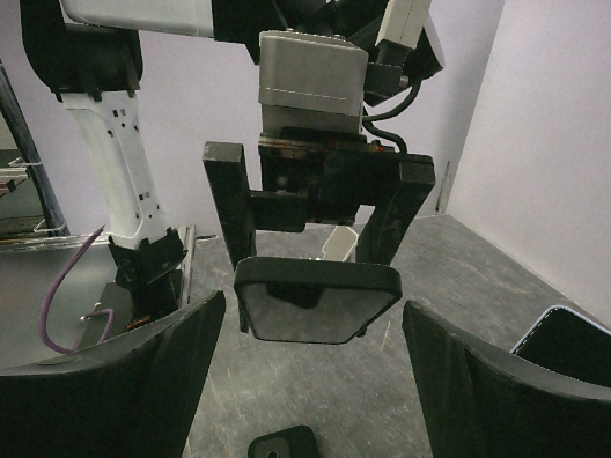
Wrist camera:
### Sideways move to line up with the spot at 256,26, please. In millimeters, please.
left by 45

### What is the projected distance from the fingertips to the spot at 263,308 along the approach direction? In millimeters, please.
8

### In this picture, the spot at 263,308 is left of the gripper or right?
left

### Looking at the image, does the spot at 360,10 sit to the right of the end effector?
Yes

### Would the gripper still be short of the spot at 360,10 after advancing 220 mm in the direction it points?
No

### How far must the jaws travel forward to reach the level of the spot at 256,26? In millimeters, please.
175

